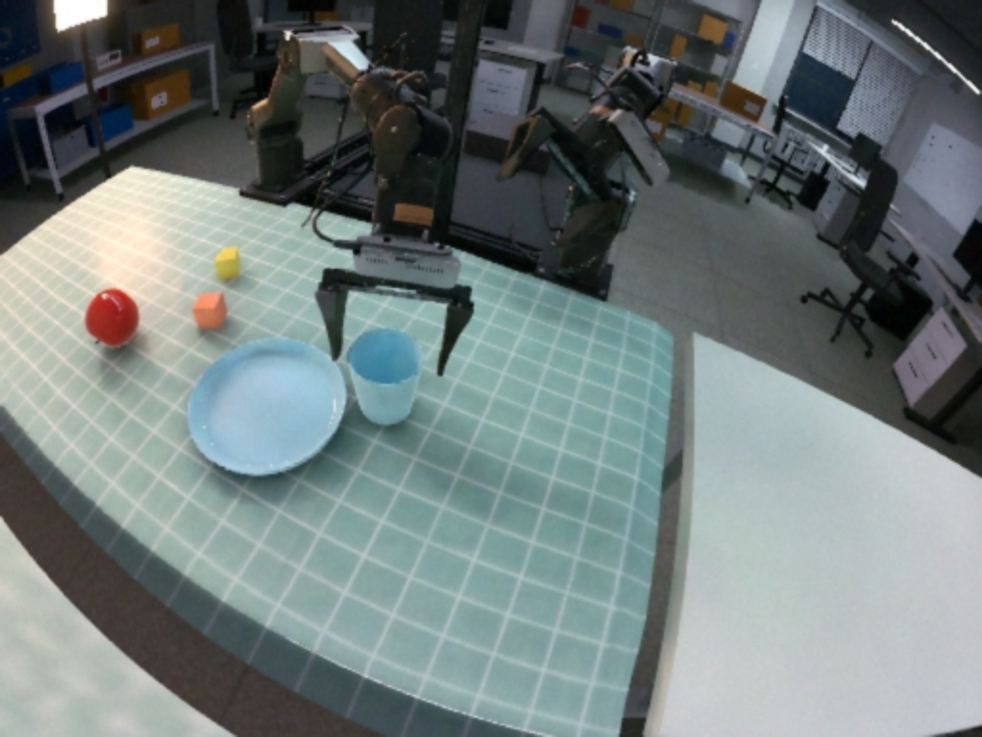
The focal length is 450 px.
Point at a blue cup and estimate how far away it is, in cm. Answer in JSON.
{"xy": [378, 357], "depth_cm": 47.3}
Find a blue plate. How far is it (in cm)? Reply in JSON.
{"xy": [234, 427], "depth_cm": 42.3}
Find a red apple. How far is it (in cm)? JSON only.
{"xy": [110, 317], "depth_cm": 41.4}
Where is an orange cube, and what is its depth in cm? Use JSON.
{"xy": [213, 315], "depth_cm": 49.9}
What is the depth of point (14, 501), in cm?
81.8
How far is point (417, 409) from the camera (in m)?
0.491
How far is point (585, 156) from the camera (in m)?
0.421
